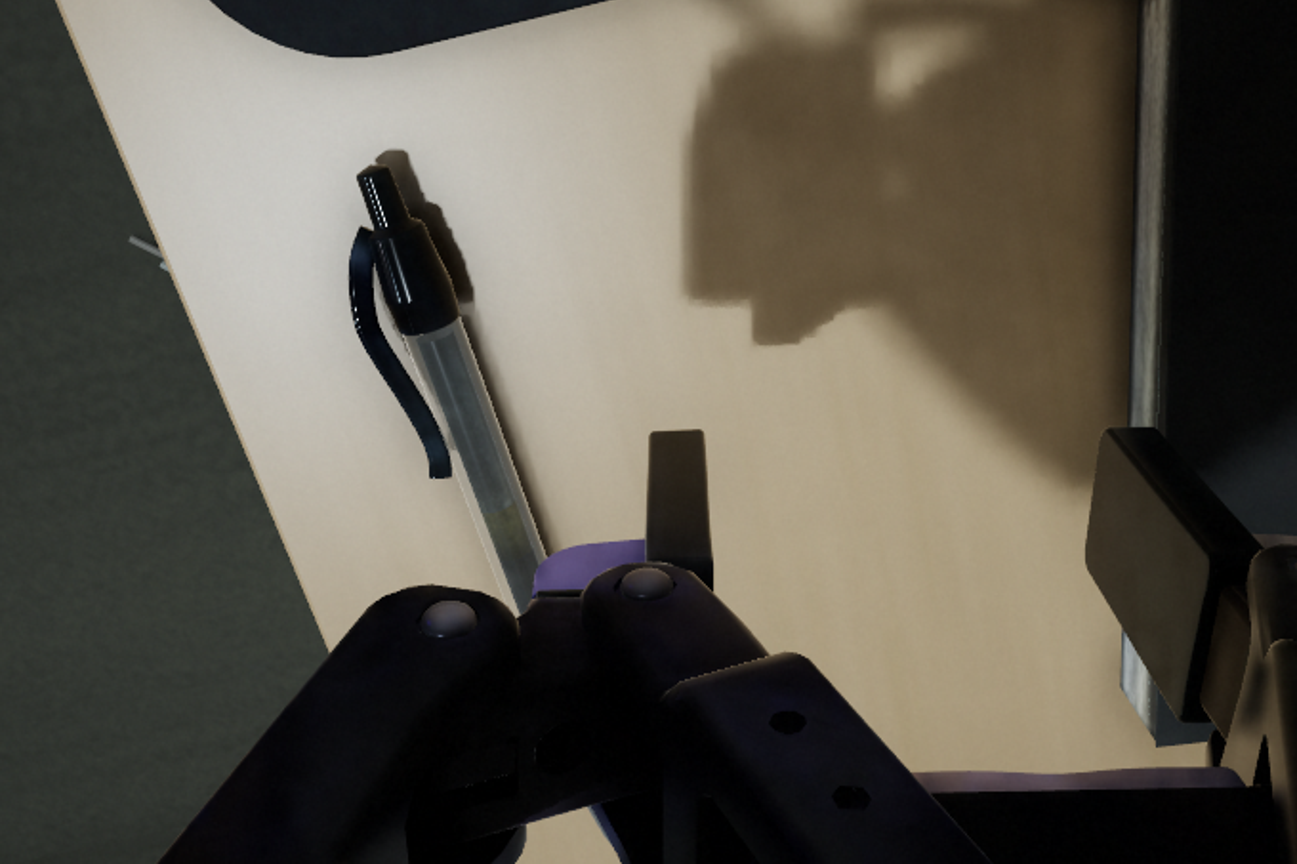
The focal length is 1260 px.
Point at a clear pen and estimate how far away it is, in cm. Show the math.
Pixel: (504, 533)
Opposite edges: (400, 405), (482, 377)
Apparent span = √((482 - 400)² + (405 - 377)²) = 87 px
Actual span ≈ 1.4 cm
Depth = focal length × actual span / apparent span = 1260 × 1.4 / 87 = 20.3 cm
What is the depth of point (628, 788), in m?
0.124
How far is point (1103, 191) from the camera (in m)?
0.211
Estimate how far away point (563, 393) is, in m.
0.220
